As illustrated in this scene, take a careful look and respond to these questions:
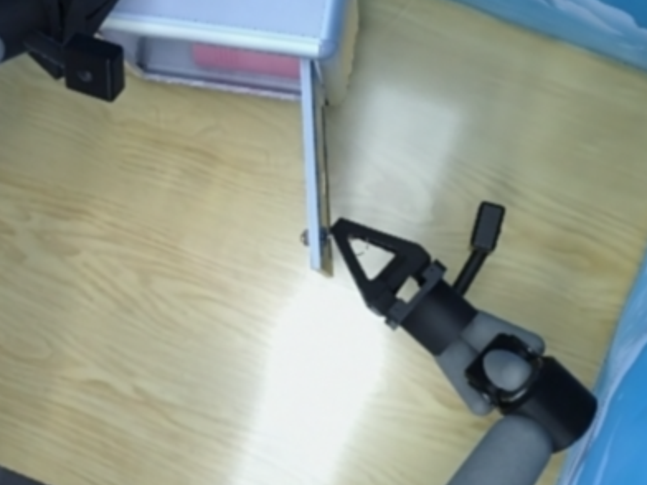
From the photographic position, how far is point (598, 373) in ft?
4.786

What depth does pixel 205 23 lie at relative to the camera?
119.5cm

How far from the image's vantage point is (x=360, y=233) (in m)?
1.309

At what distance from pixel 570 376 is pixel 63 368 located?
0.528 metres

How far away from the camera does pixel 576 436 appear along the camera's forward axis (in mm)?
1203

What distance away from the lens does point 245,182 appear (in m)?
1.477

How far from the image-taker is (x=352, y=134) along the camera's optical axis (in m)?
1.475

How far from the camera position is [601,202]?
1.465m

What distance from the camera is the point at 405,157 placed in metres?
1.473

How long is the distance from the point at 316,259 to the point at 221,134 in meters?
0.320

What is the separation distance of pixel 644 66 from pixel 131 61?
0.488 meters

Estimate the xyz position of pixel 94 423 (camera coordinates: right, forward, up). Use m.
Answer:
(-0.227, 1.473, -0.180)

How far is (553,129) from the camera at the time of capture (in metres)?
1.469

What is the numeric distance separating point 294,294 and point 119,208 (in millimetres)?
195

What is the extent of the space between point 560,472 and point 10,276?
0.575 m

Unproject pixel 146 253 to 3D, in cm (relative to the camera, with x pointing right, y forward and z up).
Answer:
(-17.7, 147.8, -1.1)

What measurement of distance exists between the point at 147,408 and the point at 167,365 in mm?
47

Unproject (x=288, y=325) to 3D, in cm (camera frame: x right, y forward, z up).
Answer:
(-3.5, 147.0, -8.2)
